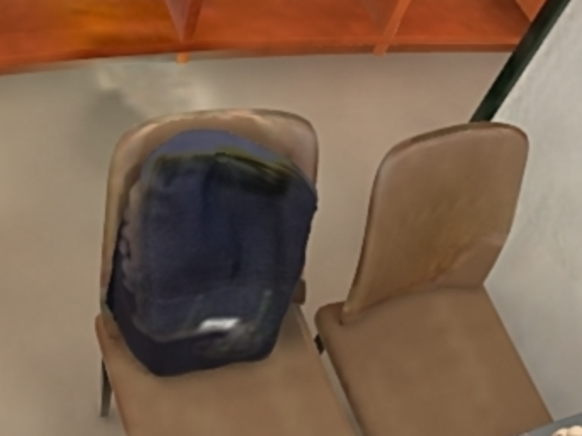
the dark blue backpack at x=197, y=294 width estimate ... 1.1 ft
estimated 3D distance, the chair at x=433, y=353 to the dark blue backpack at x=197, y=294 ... 2.0 ft
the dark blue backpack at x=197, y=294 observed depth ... 4.7 ft
